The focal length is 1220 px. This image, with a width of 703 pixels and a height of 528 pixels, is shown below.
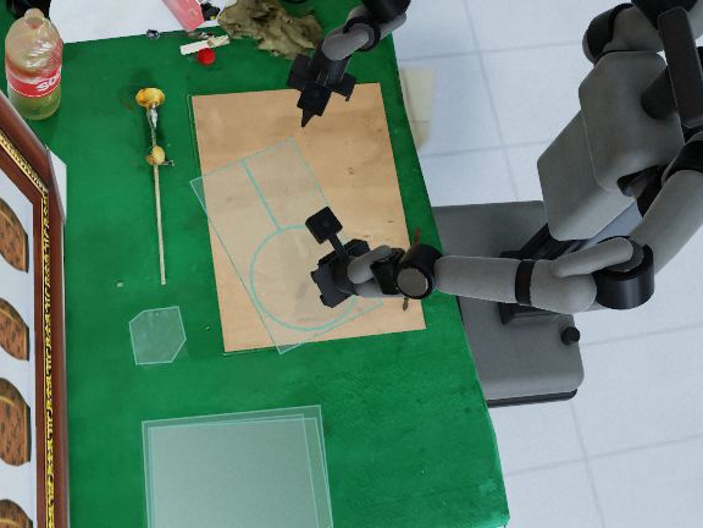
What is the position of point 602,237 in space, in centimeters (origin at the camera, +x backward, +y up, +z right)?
(-235.8, 5.1, 48.4)

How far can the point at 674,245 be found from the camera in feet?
5.488

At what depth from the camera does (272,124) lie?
214.8 cm

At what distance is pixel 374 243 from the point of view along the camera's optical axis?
6.939ft

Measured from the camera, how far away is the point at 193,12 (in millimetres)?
2172

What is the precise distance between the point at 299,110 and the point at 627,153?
60.9cm

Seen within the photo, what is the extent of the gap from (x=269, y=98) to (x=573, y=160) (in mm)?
542

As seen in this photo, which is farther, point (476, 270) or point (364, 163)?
point (364, 163)

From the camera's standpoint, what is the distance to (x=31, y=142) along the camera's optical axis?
186.7 cm

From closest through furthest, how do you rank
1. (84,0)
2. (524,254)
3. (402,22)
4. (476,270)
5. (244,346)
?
1. (476,270)
2. (402,22)
3. (244,346)
4. (84,0)
5. (524,254)

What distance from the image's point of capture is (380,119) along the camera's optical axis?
7.195 feet

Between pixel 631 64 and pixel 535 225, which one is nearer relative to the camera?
pixel 631 64

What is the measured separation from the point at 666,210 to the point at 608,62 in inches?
12.52

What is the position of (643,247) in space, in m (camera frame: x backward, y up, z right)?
(-1.653, 0.022, 0.396)

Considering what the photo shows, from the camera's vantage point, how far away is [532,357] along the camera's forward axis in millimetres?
2829

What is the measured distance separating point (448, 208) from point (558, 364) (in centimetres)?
44.9

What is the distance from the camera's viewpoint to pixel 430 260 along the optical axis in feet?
5.676

